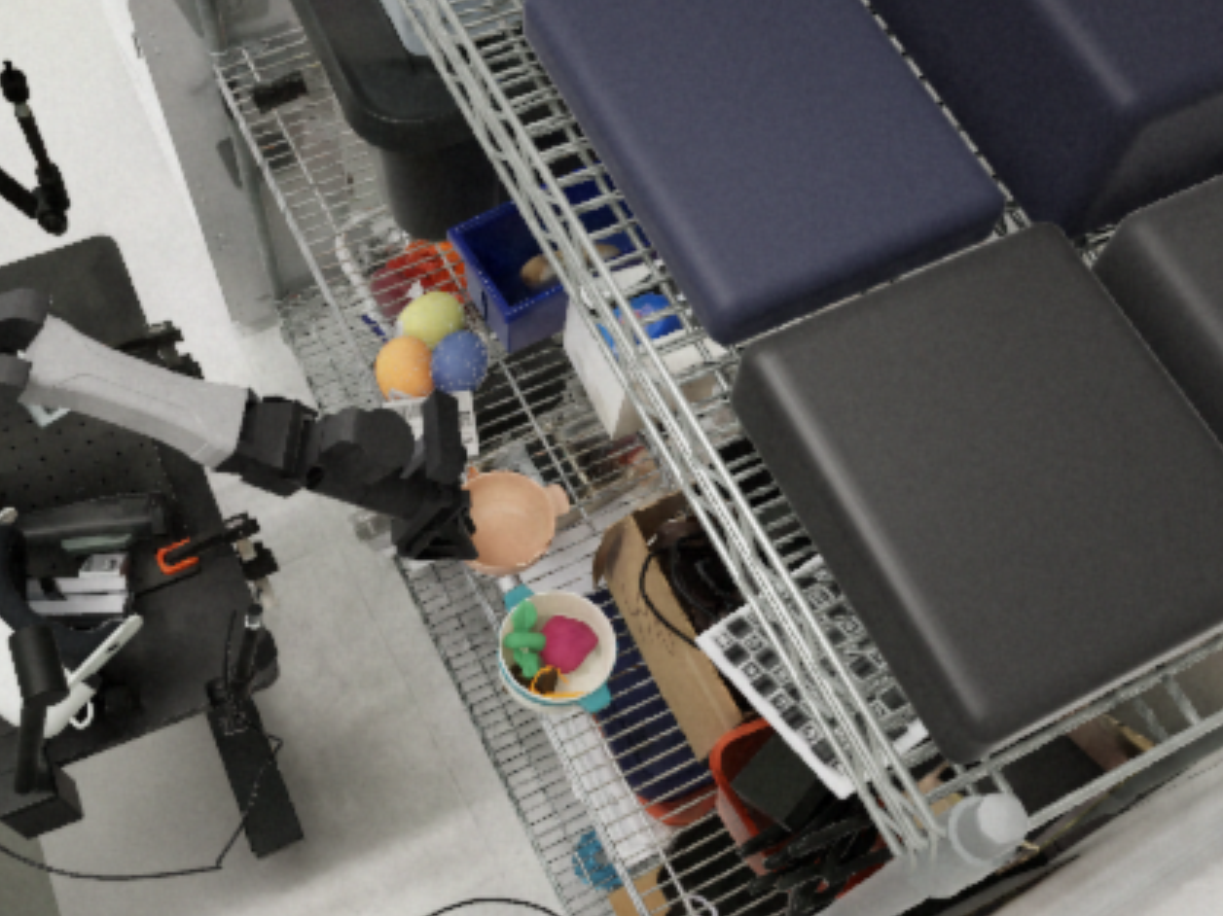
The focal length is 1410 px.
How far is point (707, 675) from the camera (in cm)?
136.1
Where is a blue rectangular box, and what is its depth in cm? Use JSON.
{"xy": [745, 115], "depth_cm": 75.5}
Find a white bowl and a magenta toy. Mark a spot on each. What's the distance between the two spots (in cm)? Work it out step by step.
White bowl: at (570, 608), depth ≈ 154.6 cm
Magenta toy: at (558, 634), depth ≈ 151.6 cm
Offset across the image ≈ 2.8 cm
Depth offset = 154.6 − 151.6 = 3.0 cm
Straight-line distance = √(offset across the image² + depth offset²) = √(2.8² + 3.0²) = 4.1 cm
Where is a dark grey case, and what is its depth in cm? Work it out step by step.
Pixel: (1107, 491)
Opposite edges: (894, 280), (1134, 676)
Span in the image = √((1134 − 894)² + (676 − 280)²) = 463 px
True span ≈ 21.8 cm
Distance = focal length × true span ÷ span in the image = 1410 × 21.8 ÷ 463 = 66.4 cm
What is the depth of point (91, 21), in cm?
278.2
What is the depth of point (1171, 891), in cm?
79.3
